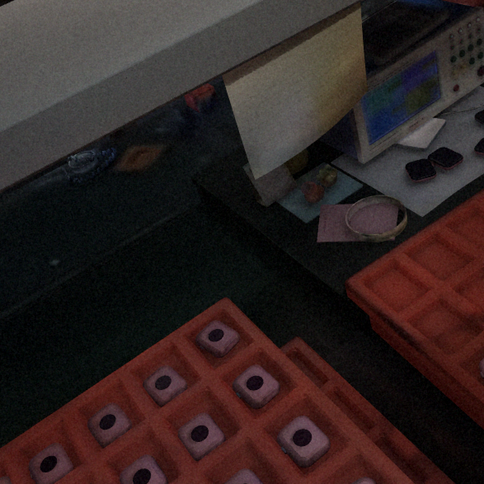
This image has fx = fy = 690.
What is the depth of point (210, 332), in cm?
77.7
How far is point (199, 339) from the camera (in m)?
0.775
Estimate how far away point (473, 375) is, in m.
0.725
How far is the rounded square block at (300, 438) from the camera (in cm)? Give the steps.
True size ≈ 4.5 cm
Opposite edges: (287, 424), (319, 459)
Apparent size = √((319 − 287)² + (459 − 424)²) = 47 px
Distance from the camera = focal length × true size ÷ apparent size = 690 × 4.5 ÷ 47 = 66.1 cm
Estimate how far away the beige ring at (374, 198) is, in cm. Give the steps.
True size ≈ 8.5 cm
Opposite edges: (345, 218), (407, 218)
Apparent size = 407 − 345 = 62 px
Distance from the camera = focal length × true size ÷ apparent size = 690 × 8.5 ÷ 62 = 94.6 cm
